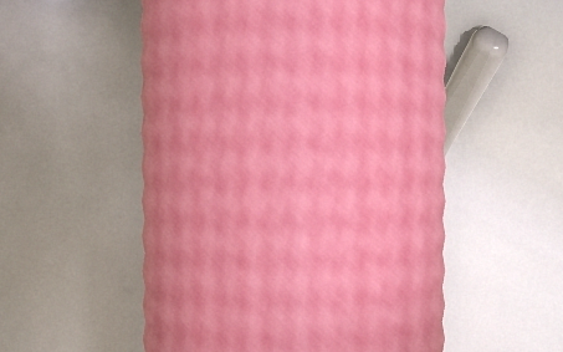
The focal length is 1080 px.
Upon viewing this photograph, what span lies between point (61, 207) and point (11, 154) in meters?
0.010

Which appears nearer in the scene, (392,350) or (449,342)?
(392,350)

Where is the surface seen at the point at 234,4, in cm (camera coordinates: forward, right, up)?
(7.4, -0.3, 1.2)

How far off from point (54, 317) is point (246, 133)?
0.079m

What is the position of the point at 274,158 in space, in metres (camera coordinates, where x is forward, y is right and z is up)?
(0.073, -0.001, 0.001)

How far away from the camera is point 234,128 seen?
2.91 inches

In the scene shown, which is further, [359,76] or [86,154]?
[86,154]

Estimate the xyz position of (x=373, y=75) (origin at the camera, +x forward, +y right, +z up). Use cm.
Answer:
(7.5, 0.6, 0.7)

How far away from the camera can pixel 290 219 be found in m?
0.073

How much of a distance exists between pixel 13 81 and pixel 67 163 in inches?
0.56

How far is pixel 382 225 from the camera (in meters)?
0.075

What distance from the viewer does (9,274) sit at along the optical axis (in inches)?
5.74

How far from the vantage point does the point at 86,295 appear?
145 mm

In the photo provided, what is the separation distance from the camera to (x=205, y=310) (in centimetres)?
7.5

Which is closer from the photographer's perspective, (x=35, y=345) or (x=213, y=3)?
(x=213, y=3)

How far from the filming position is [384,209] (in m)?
0.075

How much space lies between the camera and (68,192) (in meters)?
0.149

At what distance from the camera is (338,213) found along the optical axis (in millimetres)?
74

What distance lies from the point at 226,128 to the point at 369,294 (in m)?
0.015

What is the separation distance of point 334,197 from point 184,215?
0.011 m
